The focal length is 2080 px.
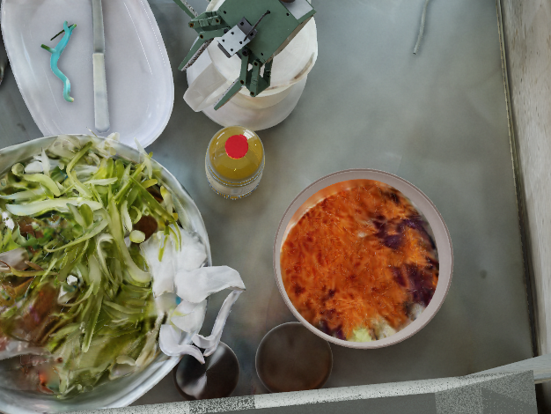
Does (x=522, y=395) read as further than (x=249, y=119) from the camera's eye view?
No

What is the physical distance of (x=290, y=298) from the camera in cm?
306.5

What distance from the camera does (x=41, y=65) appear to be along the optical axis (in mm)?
3157

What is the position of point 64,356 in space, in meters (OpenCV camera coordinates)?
(-0.306, 0.217, 3.030)

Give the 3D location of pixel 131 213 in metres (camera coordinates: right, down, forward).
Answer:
(-0.210, 0.010, 3.039)

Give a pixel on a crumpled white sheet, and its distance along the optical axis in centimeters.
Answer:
(160, 256), 302.2 centimeters

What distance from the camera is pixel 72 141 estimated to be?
9.999ft

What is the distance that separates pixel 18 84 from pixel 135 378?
0.47 m

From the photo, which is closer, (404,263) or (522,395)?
(522,395)

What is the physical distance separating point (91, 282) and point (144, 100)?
322 millimetres

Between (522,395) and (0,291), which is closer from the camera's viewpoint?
(522,395)

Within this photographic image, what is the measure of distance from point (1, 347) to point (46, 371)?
0.08 m

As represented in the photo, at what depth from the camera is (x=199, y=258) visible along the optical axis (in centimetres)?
302.2

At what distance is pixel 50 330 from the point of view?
9.893 ft

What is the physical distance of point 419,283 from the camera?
3062 millimetres

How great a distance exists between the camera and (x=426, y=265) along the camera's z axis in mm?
3071

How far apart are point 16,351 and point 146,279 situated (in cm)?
21.5

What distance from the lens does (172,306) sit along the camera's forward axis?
3022mm
